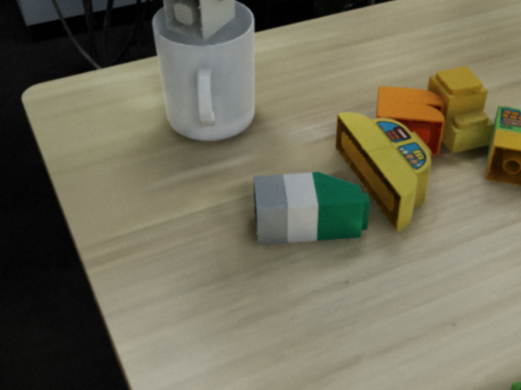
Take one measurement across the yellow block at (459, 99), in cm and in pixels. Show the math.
Real size: about 6.2 cm
Edges: (452, 68), (471, 149)
Apparent size = sqrt((471 - 452)^2 + (149 - 68)^2) = 83 px
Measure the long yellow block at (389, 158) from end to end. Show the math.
Real size: about 8.2 cm
Edges: (356, 112), (422, 204)
Apparent size = sqrt((422 - 356)^2 + (204 - 112)^2) = 113 px
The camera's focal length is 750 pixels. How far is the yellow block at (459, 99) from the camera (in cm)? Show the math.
Depth = focal length * real size / apparent size = 750 * 6.2 / 83 = 56.0 cm
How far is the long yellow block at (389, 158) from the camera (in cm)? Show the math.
Depth = focal length * real size / apparent size = 750 * 8.2 / 113 = 54.4 cm
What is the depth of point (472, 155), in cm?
55.3
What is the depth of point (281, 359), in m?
0.417
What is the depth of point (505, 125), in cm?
52.6
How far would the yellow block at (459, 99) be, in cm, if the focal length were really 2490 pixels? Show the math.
Depth = focal length * real size / apparent size = 2490 * 6.2 / 83 = 186.0 cm
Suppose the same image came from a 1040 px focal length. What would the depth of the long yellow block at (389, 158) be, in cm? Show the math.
Depth = focal length * real size / apparent size = 1040 * 8.2 / 113 = 75.5 cm
